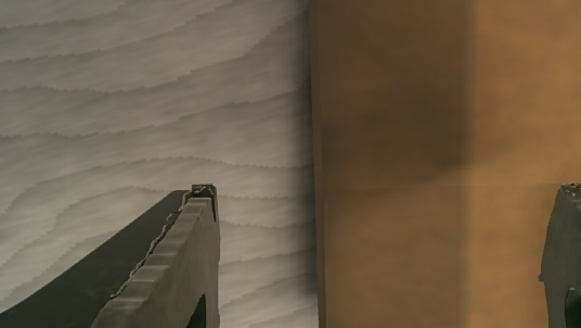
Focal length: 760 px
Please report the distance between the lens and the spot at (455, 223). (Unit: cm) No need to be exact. ~11 cm
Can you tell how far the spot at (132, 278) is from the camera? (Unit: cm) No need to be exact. ~7 cm
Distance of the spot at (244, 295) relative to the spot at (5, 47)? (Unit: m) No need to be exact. ~0.06 m
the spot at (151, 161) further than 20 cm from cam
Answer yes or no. No
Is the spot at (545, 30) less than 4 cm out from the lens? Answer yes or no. No
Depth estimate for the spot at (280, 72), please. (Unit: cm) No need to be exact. ~12 cm
